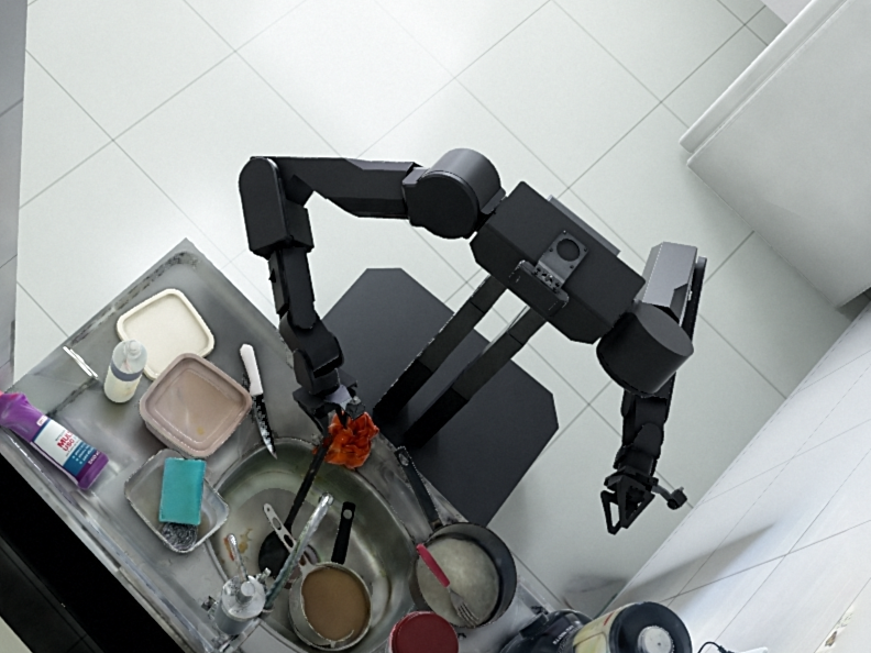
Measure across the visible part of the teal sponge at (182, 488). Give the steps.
True span ≈ 11.0 cm
Edges: (179, 523), (185, 459)
Apparent span = sqrt((185 - 179)^2 + (523 - 459)^2) = 64 px
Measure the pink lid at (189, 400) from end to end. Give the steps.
True span ≈ 16.5 cm
Edges: (158, 376), (230, 433)
Apparent span = sqrt((230 - 158)^2 + (433 - 376)^2) = 92 px
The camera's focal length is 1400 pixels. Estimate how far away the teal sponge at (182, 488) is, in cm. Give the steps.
Distance = focal length * true span / apparent span = 1400 * 11.0 / 64 = 240.6 cm
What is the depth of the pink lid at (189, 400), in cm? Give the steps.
Distance = focal length * true span / apparent span = 1400 * 16.5 / 92 = 251.1 cm
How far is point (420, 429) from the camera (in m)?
3.196
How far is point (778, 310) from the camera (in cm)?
395.9
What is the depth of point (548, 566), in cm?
348.8
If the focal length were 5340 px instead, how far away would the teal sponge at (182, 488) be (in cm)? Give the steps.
Distance = focal length * true span / apparent span = 5340 * 11.0 / 64 = 917.8 cm
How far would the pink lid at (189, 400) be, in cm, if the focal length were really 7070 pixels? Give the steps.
Distance = focal length * true span / apparent span = 7070 * 16.5 / 92 = 1268.0 cm
